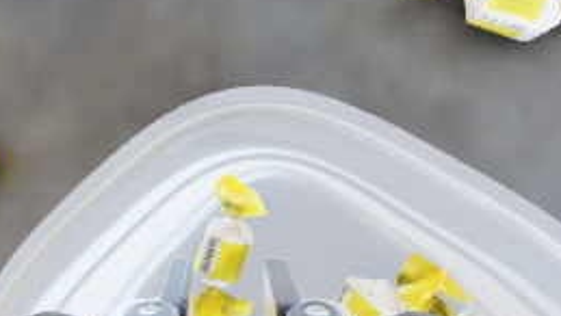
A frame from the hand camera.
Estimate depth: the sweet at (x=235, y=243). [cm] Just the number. 13.6
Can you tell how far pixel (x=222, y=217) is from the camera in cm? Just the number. 14.3
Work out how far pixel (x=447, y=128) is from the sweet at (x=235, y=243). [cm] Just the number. 7.7
